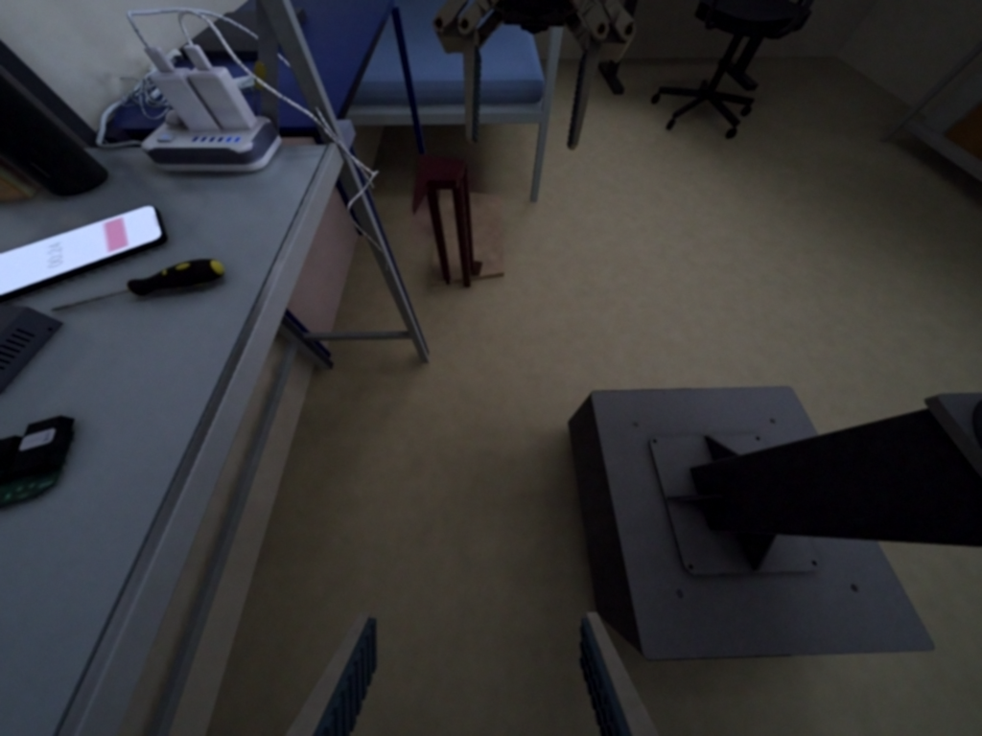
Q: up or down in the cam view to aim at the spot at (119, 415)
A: Up.
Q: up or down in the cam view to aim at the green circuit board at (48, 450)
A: Up.
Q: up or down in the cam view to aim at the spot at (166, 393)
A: Up.
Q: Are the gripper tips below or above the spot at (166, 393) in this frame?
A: Below.
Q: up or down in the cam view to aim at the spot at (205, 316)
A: Up.
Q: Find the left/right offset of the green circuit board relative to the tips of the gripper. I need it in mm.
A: Left by 316 millimeters.
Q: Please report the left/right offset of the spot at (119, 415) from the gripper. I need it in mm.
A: Left by 297 millimeters.
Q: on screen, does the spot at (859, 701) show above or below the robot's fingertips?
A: Below.
